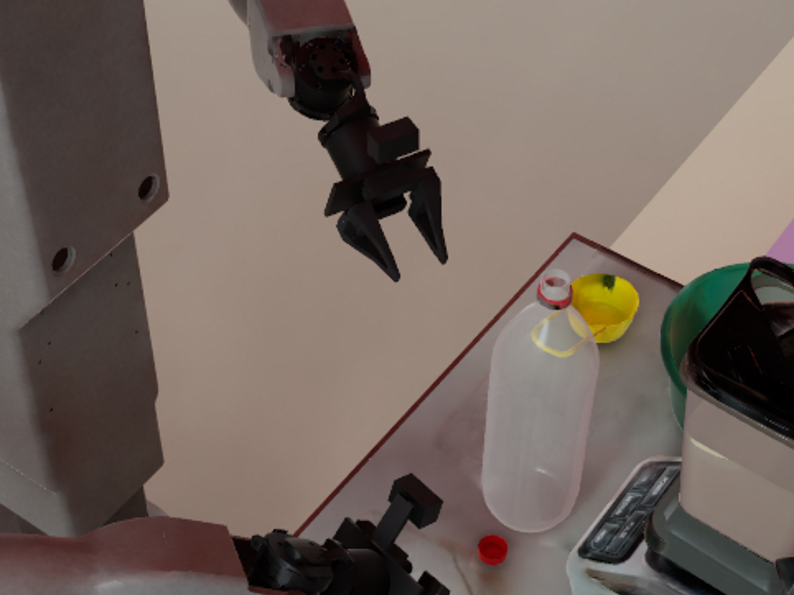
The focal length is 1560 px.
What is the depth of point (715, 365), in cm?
121.9
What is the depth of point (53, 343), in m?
1.59
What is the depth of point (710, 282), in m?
1.74
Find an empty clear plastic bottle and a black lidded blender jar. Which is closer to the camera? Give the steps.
Empty clear plastic bottle: at (544, 363), depth ≈ 143.5 cm
Black lidded blender jar: at (776, 498), depth ≈ 126.5 cm
Depths: 126.5 < 143.5
Closer: black lidded blender jar
